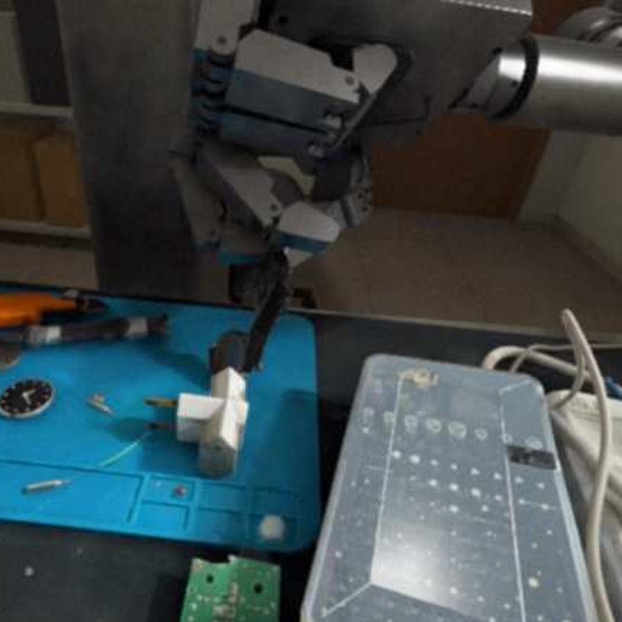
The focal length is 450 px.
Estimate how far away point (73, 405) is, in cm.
27.9
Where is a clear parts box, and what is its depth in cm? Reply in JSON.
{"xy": [478, 477], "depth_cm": 18.9}
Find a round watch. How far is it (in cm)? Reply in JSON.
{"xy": [37, 395], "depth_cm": 27.7}
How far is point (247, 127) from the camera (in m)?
0.221
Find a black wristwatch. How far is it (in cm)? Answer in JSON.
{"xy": [273, 286], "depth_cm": 27.0}
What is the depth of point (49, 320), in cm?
35.0
